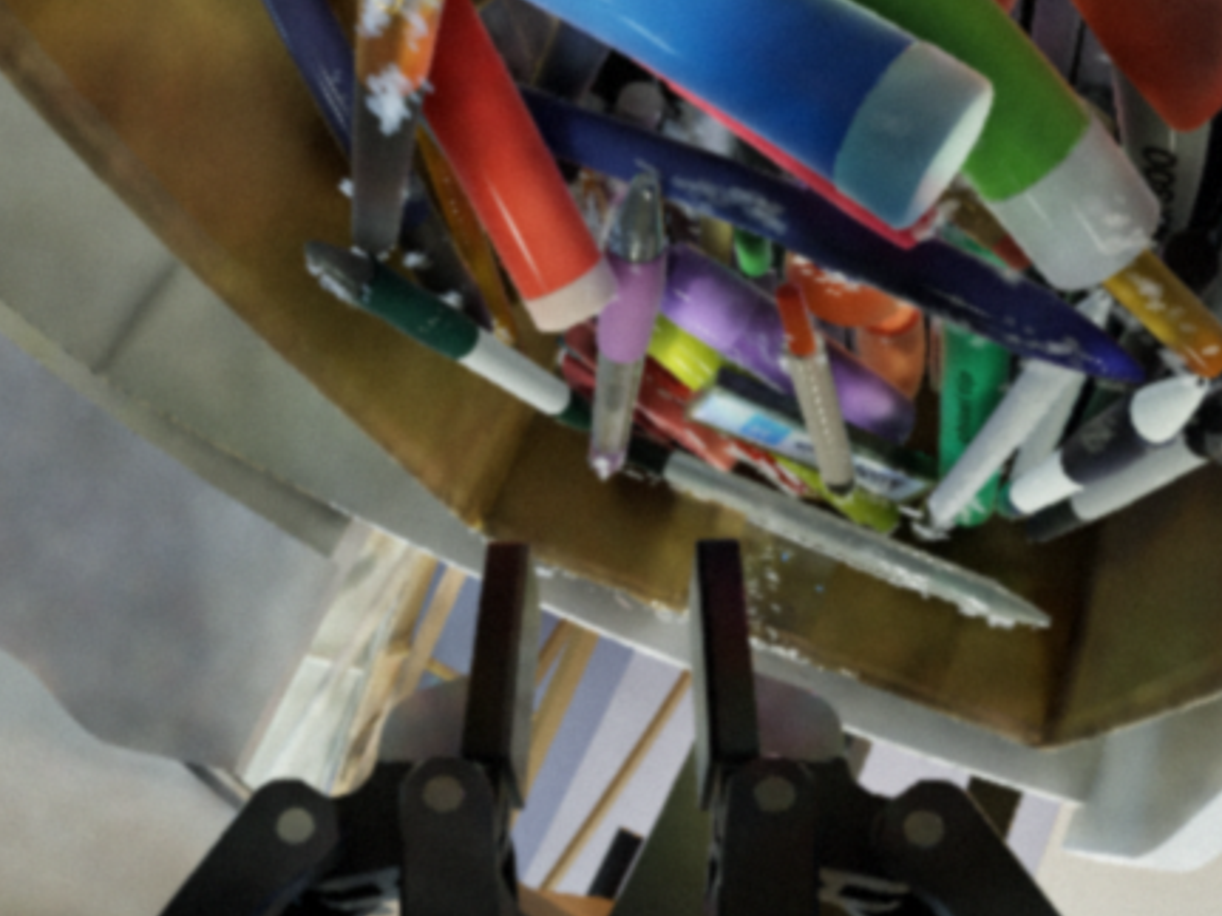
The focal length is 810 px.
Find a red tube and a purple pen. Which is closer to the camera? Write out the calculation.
Red tube: pixel (489, 143), depth ≈ 12.2 cm
Purple pen: pixel (630, 333), depth ≈ 15.7 cm
Compare the depths: 12.2 < 15.7
Answer: red tube
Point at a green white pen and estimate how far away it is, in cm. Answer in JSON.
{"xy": [364, 276], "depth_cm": 16.3}
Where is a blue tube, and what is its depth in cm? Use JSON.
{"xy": [766, 21], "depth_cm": 6.2}
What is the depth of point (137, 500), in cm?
22.2
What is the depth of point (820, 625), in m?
0.225
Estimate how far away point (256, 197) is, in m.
0.153
